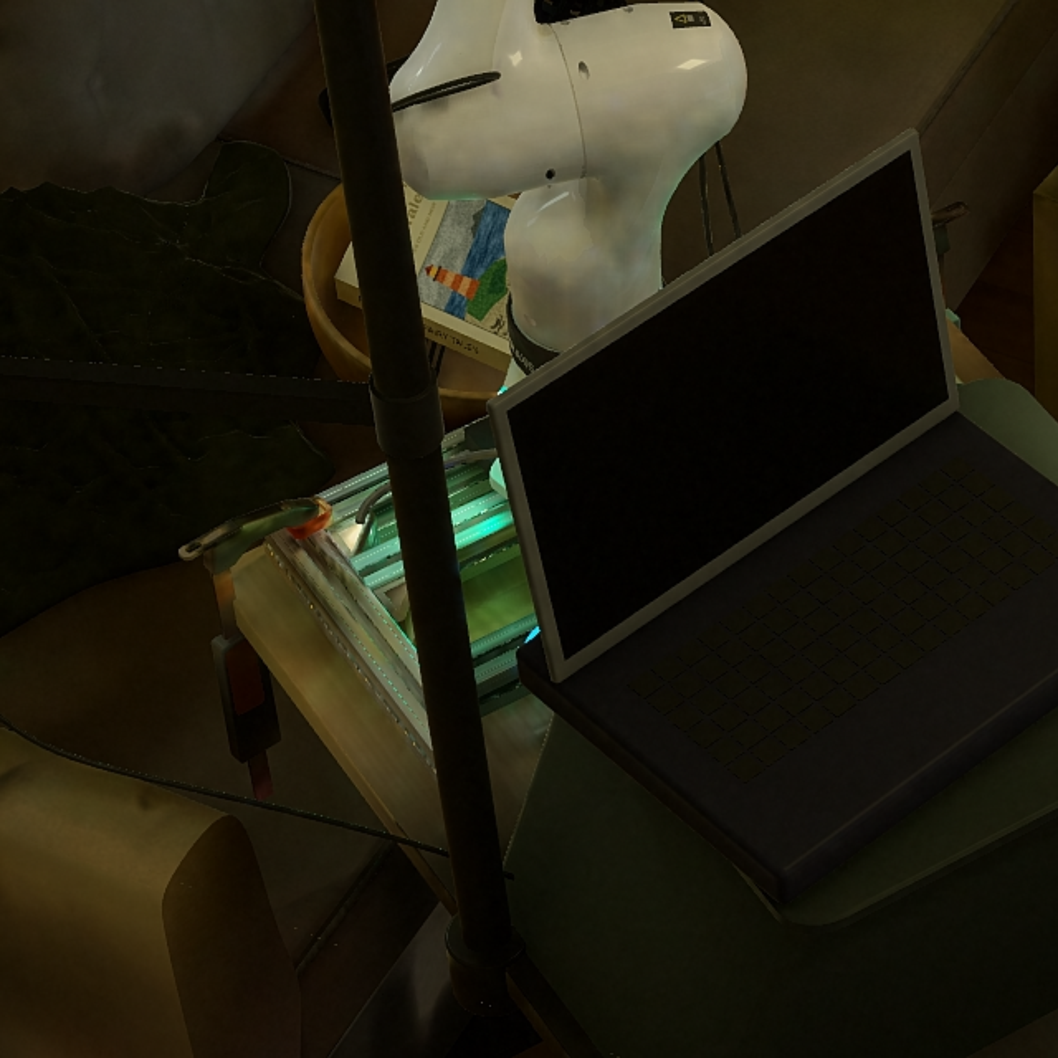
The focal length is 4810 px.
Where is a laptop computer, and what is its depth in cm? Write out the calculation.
Position in the image: (817, 435)
Endpoints: (647, 297), (958, 778)
Apparent size = √((958 − 647)² + (778 − 297)²) = 573 px
Real size ≈ 37.0 cm
Depth = focal length × real size ÷ apparent size = 4810 × 37.0 ÷ 573 = 310.6 cm
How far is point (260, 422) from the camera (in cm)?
406.8
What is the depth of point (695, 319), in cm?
309.2
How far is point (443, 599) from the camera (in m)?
3.057
